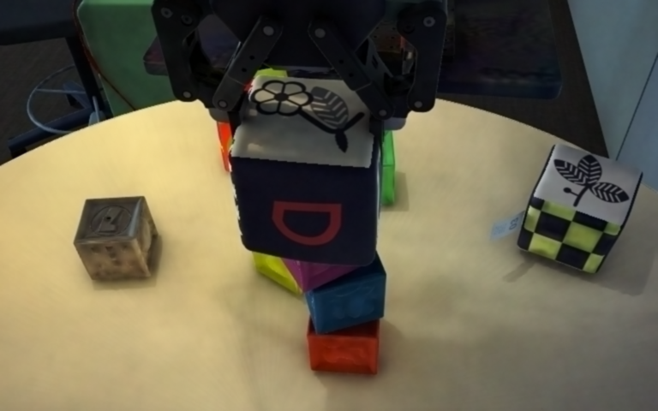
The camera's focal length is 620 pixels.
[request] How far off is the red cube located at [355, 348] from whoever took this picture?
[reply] approximately 48.9 cm
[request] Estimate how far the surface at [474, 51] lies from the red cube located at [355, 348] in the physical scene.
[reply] approximately 56.9 cm
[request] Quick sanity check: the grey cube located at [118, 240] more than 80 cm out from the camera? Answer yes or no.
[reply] no
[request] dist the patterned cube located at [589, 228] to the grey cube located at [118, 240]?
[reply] approximately 40.5 cm
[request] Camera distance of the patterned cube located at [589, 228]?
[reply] approximately 52.5 cm
